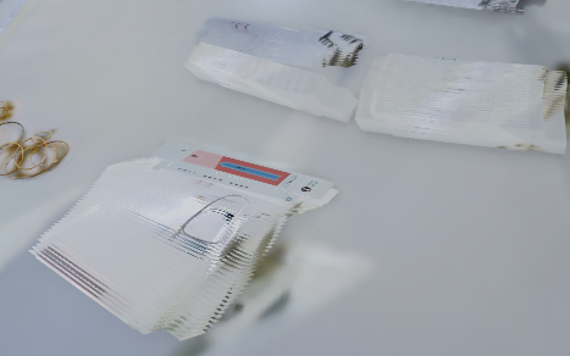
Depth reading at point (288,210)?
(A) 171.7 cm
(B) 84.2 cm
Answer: B
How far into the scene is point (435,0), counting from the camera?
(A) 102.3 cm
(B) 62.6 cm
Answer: A
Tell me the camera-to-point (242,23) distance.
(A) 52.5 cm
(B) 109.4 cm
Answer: B
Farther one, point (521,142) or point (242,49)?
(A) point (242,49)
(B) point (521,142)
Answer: A
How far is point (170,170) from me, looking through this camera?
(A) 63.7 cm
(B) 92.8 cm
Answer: B
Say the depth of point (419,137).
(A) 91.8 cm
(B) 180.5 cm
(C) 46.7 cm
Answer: A
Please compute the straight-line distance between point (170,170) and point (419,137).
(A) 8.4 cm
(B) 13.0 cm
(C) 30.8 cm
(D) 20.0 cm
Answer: C
